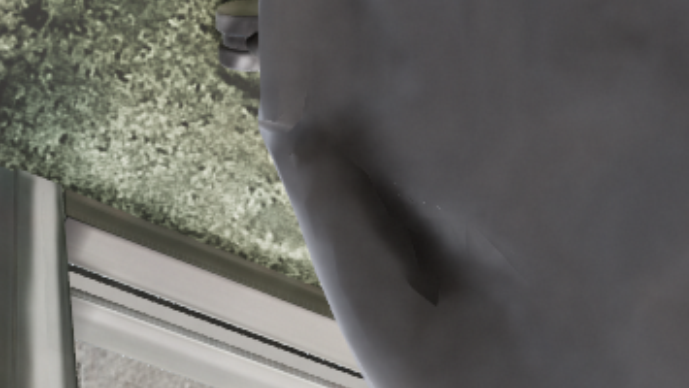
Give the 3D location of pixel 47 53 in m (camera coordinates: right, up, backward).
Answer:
(-0.274, 0.130, -1.338)

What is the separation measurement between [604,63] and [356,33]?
78mm

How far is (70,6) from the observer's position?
4.350 ft

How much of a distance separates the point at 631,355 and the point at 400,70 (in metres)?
0.074

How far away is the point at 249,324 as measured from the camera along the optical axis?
1.410m

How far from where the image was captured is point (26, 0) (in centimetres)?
131.5

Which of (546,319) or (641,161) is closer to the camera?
(641,161)

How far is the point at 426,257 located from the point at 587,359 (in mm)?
52

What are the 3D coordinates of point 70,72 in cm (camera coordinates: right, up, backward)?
(-25.4, 11.3, -134.9)

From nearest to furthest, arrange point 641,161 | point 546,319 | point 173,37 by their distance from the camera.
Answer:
point 641,161 → point 546,319 → point 173,37

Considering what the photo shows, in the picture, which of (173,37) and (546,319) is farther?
(173,37)

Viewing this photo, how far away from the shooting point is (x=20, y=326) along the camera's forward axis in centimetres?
108.3

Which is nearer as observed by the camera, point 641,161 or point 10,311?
point 641,161

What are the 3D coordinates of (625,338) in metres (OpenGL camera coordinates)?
(0.038, -0.020, -0.201)

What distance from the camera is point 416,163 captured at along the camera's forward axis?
24.7cm

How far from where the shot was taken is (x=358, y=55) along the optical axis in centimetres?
26.7

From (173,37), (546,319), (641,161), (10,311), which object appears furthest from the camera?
(173,37)

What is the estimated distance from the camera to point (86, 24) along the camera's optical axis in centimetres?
133.5

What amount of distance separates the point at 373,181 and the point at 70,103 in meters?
1.131

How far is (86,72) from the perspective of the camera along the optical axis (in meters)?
1.352

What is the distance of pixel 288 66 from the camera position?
0.278 m

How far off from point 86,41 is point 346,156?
1.108 m
